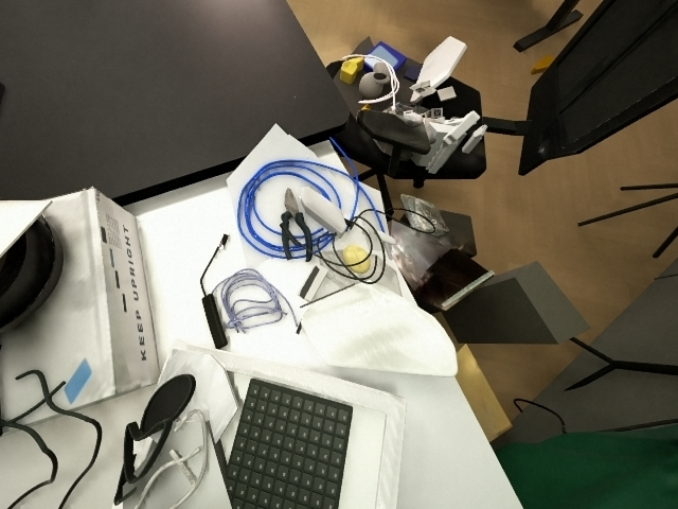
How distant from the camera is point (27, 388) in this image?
1.062ft

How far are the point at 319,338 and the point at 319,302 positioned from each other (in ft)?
0.20

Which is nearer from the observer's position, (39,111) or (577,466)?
(39,111)

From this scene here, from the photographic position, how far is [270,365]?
0.43m

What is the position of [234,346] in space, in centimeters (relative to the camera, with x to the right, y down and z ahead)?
(-19.2, 16.6, 47.6)

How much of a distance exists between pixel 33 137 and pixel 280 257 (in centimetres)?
58.8

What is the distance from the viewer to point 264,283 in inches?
19.90

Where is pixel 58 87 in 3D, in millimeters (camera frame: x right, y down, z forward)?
(-643, -381, 572)

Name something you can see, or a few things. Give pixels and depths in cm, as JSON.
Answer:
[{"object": "purple cable coil", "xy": [227, 309], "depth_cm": 48.3}, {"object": "pliers", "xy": [288, 199], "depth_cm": 56.7}, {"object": "white cardboard box", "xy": [108, 317], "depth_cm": 36.2}]

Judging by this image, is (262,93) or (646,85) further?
(646,85)

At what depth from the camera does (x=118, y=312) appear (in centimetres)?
38.5

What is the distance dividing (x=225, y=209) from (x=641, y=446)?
993 millimetres

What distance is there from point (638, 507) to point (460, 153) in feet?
2.97

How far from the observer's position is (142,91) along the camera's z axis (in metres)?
0.59

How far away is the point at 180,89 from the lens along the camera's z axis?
60.7 centimetres

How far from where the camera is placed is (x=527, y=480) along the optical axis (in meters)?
0.65

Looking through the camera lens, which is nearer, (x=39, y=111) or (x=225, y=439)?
(x=225, y=439)

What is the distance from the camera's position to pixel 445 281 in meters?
0.80
